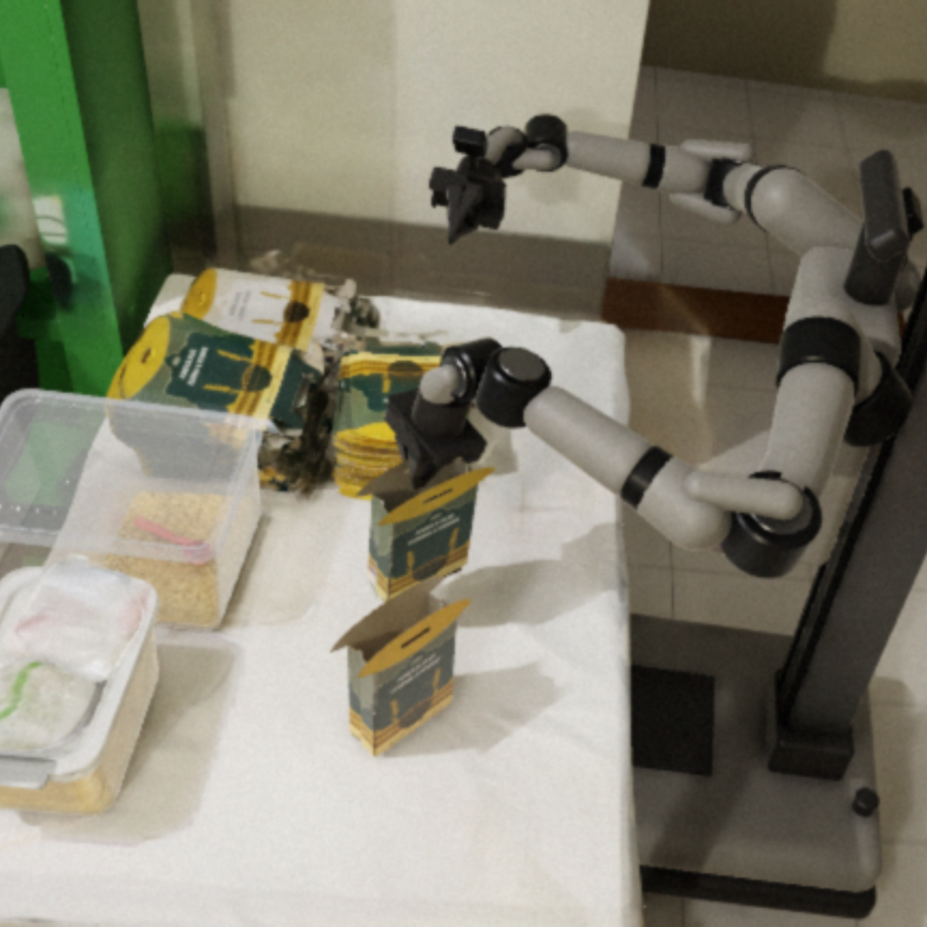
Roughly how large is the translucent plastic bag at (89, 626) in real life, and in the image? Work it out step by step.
Real size ≈ 10.9 cm
Edge pixels: (33, 594), (124, 647)
Size in pixels = √((124 - 33)² + (647 - 594)²) = 105 px
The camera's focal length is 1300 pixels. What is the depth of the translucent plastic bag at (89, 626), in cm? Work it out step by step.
Distance from the camera = focal length × real size / size in pixels = 1300 × 10.9 / 105 = 135.0 cm
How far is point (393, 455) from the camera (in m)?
1.676
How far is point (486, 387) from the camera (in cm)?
125.8
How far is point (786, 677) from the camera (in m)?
2.084
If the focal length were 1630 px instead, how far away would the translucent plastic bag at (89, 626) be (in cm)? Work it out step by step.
Distance from the camera = focal length × real size / size in pixels = 1630 × 10.9 / 105 = 169.2 cm
